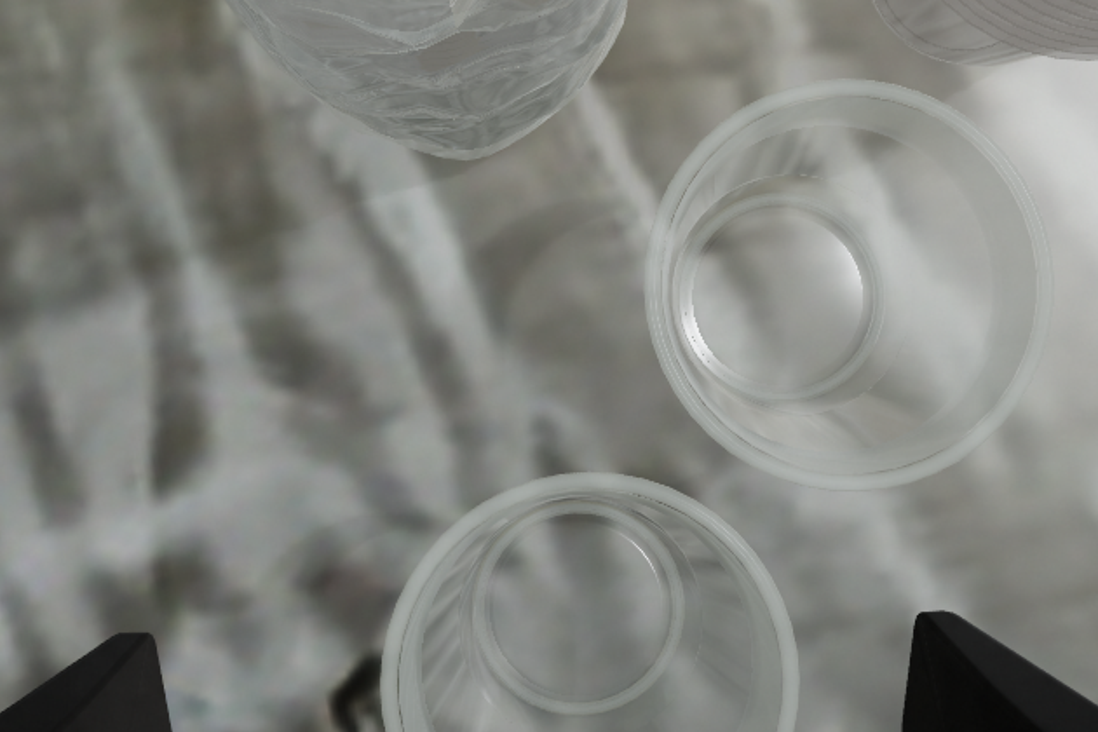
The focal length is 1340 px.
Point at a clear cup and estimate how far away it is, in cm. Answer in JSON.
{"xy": [582, 623], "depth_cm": 19.4}
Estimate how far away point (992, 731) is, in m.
0.090
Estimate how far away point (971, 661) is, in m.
0.095
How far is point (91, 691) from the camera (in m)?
0.093
